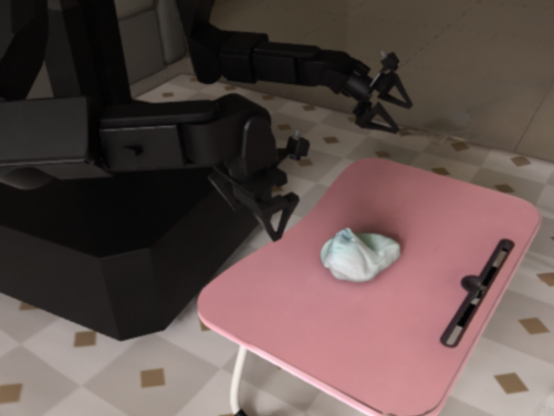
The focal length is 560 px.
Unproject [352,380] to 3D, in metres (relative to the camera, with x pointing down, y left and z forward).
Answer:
(0.227, -0.099, 0.735)

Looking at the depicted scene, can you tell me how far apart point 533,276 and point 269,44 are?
79.9cm

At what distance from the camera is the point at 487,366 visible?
1.070 metres

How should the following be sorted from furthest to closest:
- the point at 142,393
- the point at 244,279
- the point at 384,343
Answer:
1. the point at 142,393
2. the point at 244,279
3. the point at 384,343

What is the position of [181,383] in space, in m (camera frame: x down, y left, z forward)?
(0.333, 0.181, 1.056)

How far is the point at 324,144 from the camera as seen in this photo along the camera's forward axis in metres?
1.851

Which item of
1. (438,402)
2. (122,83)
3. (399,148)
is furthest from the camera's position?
(399,148)

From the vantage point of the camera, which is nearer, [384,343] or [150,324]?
[384,343]

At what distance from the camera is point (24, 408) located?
1.000 m

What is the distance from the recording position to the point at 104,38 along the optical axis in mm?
1145

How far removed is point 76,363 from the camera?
1.098 meters

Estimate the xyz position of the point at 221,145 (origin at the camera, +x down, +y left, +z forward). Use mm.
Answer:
(-81, 71, 718)

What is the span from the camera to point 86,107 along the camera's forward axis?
68.1cm

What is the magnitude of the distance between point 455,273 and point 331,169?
844 millimetres

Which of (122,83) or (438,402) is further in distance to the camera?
(122,83)

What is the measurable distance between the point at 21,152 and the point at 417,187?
74.8cm

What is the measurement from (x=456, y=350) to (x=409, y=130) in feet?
4.070

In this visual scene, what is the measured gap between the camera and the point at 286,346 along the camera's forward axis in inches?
30.89

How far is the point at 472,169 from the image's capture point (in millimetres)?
1683

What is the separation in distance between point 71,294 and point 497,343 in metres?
0.850

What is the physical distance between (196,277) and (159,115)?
0.556 m

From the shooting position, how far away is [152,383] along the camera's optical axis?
3.465 ft

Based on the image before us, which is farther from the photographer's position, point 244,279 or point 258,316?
point 244,279
